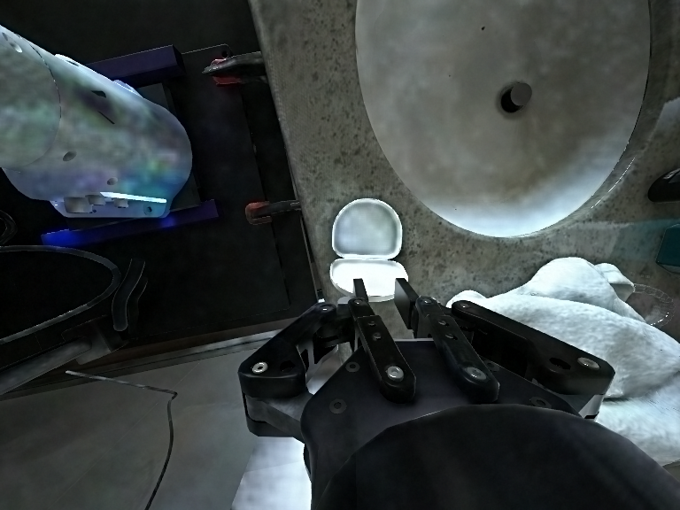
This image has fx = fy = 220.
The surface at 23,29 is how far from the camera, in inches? Approximately 13.4in
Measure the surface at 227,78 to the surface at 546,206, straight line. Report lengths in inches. Approximately 19.9in
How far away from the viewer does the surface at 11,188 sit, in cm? Approximately 35.9cm
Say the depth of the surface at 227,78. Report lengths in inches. Approximately 12.8in
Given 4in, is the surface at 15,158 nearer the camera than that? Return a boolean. False
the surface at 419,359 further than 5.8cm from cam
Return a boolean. True
